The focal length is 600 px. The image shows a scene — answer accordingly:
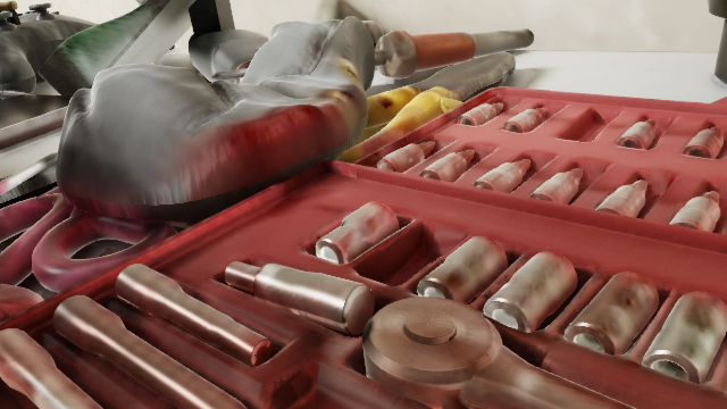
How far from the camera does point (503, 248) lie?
0.163 metres

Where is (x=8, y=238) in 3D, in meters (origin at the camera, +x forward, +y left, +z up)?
(0.230, 0.137, -0.013)

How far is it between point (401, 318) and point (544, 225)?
0.064 meters

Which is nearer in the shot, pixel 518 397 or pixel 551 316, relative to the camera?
pixel 518 397

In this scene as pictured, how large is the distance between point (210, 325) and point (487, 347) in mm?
63

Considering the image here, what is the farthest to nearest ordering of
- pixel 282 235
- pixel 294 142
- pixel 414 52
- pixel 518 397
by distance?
pixel 414 52 → pixel 294 142 → pixel 282 235 → pixel 518 397

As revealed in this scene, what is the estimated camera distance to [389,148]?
24.0cm

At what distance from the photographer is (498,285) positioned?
145mm

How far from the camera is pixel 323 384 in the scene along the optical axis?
0.125 metres

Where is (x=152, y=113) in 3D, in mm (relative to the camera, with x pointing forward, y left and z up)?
(204, 72, 31)

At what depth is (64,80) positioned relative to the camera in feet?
1.294

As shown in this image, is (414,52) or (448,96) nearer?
(448,96)

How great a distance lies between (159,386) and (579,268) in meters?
0.103

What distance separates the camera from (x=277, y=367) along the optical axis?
0.126 meters

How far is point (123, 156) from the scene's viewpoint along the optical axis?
7.91 inches

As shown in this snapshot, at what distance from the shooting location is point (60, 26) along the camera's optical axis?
0.514m
